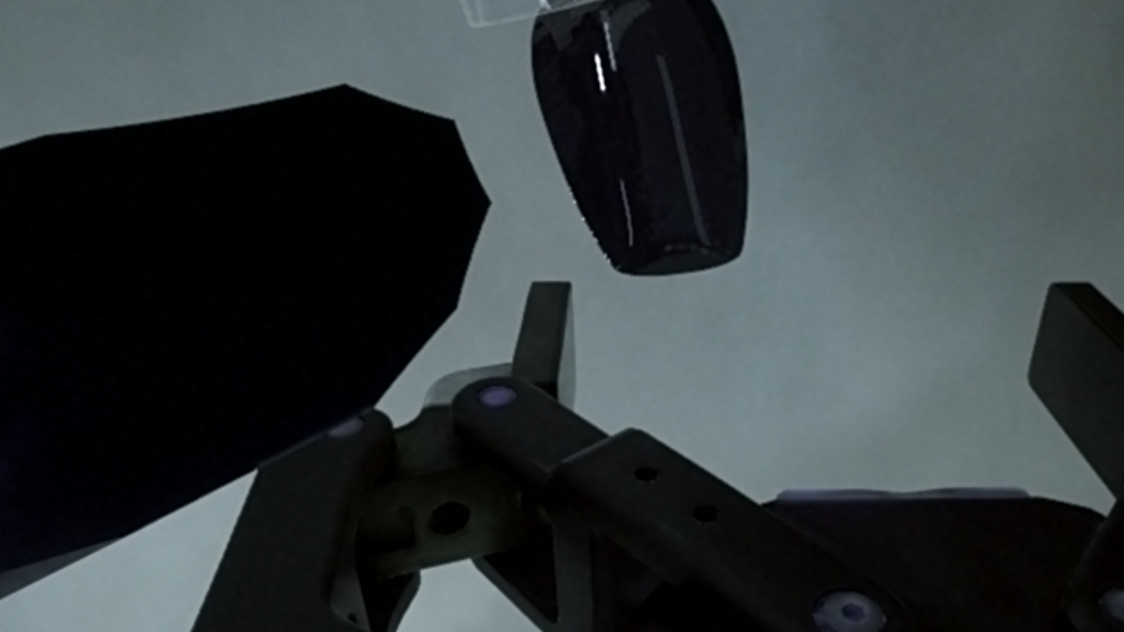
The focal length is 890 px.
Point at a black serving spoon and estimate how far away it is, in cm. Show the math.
Pixel: (656, 75)
Endpoints: (557, 158), (743, 111)
Span in the image = √((743 − 557)² + (158 − 111)²) = 192 px
Real span ≈ 5.3 cm
Distance from the camera = focal length × real span / span in the image = 890 × 5.3 / 192 = 24.6 cm
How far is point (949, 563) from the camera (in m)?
0.09
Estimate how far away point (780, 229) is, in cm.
82.0
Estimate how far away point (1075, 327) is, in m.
0.15
